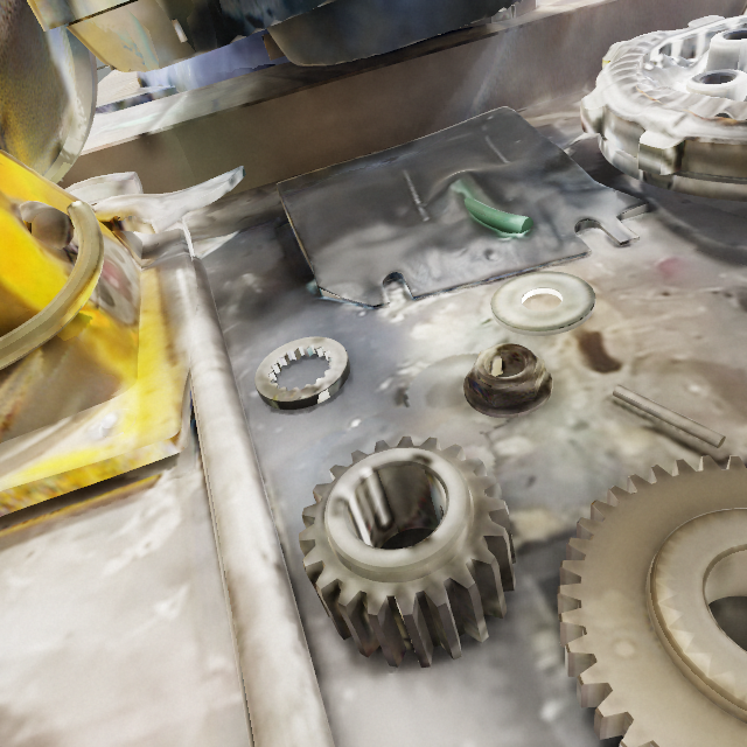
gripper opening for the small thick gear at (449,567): 36 mm
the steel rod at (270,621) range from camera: 103 mm
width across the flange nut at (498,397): 22 mm
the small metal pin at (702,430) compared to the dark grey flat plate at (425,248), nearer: the small metal pin
